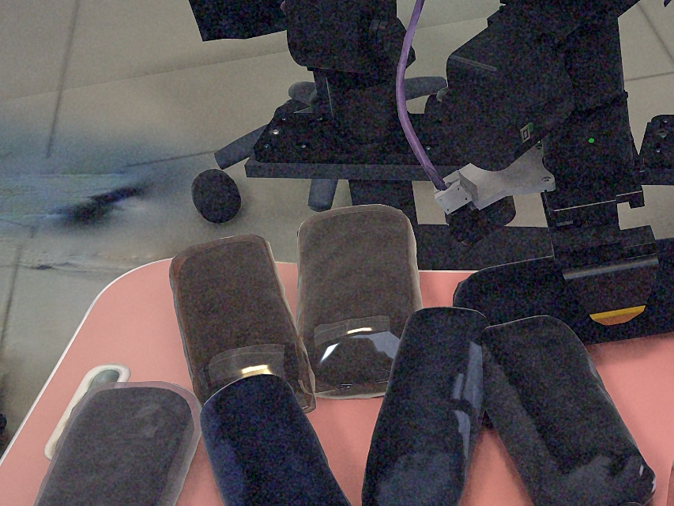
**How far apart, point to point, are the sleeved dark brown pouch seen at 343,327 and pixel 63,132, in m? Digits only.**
1.11

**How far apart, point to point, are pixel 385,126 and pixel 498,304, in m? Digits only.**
0.29

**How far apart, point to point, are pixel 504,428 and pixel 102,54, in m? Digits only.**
1.43

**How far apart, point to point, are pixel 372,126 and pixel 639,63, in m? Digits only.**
0.78

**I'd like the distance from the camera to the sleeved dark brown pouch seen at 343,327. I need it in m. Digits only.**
0.99

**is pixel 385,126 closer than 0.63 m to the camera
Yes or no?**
no

